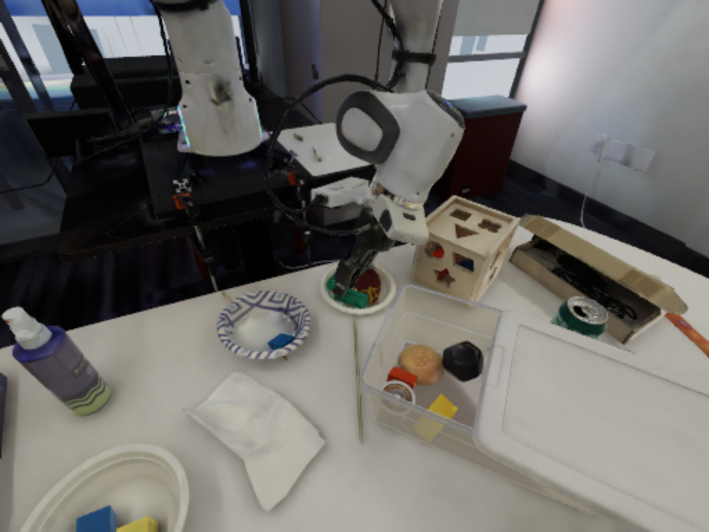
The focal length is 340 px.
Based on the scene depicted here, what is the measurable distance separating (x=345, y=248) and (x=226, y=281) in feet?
2.252

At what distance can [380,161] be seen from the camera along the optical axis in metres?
0.479

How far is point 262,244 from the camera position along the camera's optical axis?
30.89 inches

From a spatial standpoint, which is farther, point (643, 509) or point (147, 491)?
point (147, 491)

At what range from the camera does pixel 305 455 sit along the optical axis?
0.429 meters

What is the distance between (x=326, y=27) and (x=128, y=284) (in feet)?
5.010

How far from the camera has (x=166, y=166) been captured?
726mm

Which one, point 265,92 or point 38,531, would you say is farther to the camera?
point 265,92

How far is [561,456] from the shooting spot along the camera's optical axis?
1.123 ft

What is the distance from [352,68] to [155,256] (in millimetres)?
1432

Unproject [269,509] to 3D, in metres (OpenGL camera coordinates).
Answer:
(-0.096, -0.275, -0.386)

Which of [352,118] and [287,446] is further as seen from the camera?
[352,118]

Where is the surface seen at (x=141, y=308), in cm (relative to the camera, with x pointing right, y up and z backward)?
(-100.7, -20.0, -161.3)

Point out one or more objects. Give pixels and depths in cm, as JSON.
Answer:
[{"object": "crumpled white sheet", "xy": [276, 448], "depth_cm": 43.7}, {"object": "patterned bowl", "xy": [245, 322], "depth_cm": 59.9}, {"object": "plate", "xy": [387, 295], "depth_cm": 65.8}, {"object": "cardboard box", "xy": [603, 259], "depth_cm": 60.4}, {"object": "toy bun", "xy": [420, 363], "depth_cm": 53.2}]

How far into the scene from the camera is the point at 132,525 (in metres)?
0.356

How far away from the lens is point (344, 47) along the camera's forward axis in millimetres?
1474

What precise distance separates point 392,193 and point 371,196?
37 millimetres

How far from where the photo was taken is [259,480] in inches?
15.93
